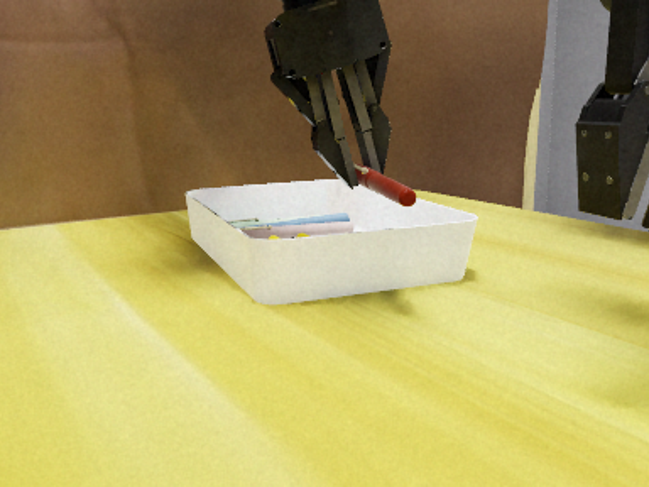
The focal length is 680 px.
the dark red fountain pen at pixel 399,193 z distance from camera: 16.4 inches
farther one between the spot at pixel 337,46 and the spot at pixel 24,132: the spot at pixel 24,132
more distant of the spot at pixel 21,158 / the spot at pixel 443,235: the spot at pixel 21,158
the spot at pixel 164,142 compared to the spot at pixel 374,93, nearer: the spot at pixel 374,93
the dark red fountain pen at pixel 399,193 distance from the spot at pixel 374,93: 4.9 inches
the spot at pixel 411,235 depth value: 19.4 inches
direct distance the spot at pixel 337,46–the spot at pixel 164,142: 16.5 inches
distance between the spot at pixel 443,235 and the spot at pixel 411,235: 1.1 inches
